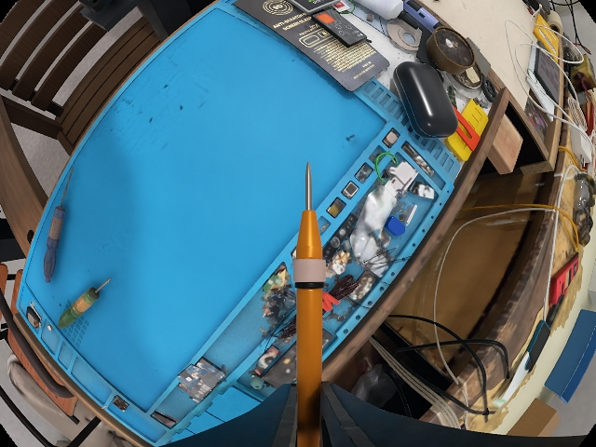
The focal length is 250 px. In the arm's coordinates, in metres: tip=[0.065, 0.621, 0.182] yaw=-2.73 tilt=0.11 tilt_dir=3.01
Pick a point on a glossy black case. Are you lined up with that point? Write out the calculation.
Glossy black case: at (433, 103)
Going straight down, the gripper lands at: (288, 296)
Error right in the image ≈ 0.123 m
Error up in the image ≈ 0.162 m
Image right, in the arm's axes = (cos(yaw), sin(yaw)) = (cos(-2.73), sin(-2.73)) = (-0.916, -0.400)
Image up, in the arm's axes = (-sin(yaw), cos(yaw)) = (0.400, -0.916)
Move = error right · image right + error up · image up = 0.123 · (-0.916, -0.400) + 0.162 · (0.400, -0.916) = (-0.048, -0.198) m
Target = tip + move = (0.065, 0.621) + (-0.048, -0.198) = (0.017, 0.423) m
Length of the move = √((-0.048)² + (-0.198)²) = 0.204 m
Lined up (within 0.02 m)? 0.204 ≥ 0.02, so no
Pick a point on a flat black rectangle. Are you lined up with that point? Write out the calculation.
Flat black rectangle: at (318, 47)
Going straight down, the gripper lands at: (288, 296)
Error right in the image ≈ 0.027 m
Error up in the image ≈ 0.220 m
Image right, in the arm's axes = (cos(yaw), sin(yaw)) = (cos(-2.73), sin(-2.73)) = (-0.916, -0.400)
Image up, in the arm's axes = (-sin(yaw), cos(yaw)) = (0.400, -0.916)
Move = error right · image right + error up · image up = 0.027 · (-0.916, -0.400) + 0.220 · (0.400, -0.916) = (0.063, -0.212) m
Target = tip + move = (0.065, 0.621) + (0.063, -0.212) = (0.128, 0.409) m
Length of the move = √(0.063² + (-0.212)²) = 0.221 m
Lined up (within 0.02 m)? 0.221 ≥ 0.02, so no
